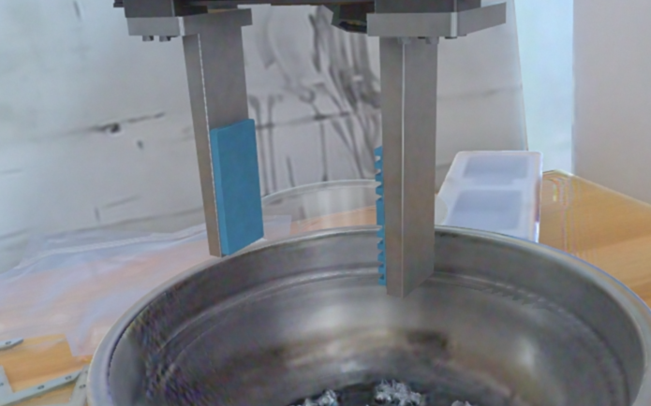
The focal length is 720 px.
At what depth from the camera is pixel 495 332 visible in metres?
0.32

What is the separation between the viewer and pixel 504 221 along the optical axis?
407 millimetres

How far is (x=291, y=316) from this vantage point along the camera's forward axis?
1.123 ft

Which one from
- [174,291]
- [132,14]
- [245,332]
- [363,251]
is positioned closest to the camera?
[132,14]

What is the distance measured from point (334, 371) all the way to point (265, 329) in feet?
0.13

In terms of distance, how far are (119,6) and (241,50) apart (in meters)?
0.04

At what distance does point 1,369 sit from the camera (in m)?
0.39

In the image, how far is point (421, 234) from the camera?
0.740 ft

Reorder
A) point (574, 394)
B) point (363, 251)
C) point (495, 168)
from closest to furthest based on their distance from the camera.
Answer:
point (574, 394)
point (363, 251)
point (495, 168)

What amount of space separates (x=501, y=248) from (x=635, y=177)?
0.916 ft

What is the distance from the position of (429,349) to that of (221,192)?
0.471 ft

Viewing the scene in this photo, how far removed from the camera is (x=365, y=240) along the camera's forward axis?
352mm

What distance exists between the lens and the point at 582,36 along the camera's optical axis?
1.901ft

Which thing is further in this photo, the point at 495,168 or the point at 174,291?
the point at 495,168

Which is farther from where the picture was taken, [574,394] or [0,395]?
[0,395]

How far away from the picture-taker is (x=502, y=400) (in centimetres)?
31.4

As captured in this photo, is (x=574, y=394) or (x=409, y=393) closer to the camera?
(x=574, y=394)

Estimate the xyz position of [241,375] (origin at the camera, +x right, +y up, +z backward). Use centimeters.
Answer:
(-3.8, -7.7, -32.3)

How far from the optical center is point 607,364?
0.26m

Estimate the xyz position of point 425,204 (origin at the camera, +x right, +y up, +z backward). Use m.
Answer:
(0.031, 0.000, -0.225)

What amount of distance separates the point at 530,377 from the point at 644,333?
7.3 centimetres

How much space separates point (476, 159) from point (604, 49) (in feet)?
0.46

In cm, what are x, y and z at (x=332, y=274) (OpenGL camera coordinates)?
(0.3, -3.5, -35.2)
